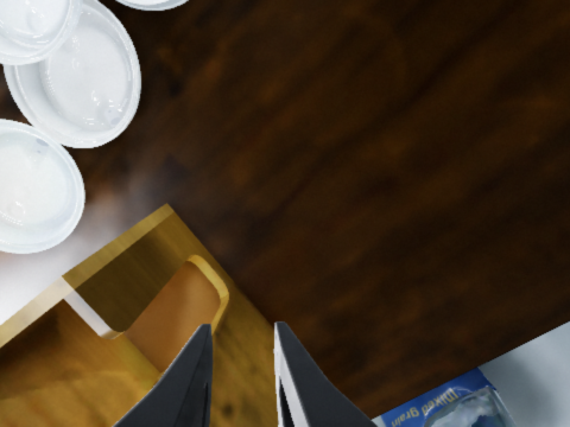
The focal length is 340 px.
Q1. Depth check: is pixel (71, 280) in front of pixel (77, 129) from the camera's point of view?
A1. yes

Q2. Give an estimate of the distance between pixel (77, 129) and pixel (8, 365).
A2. Around 15.7 cm, point to point.

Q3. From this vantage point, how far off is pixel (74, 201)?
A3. Depth: 24.1 cm.

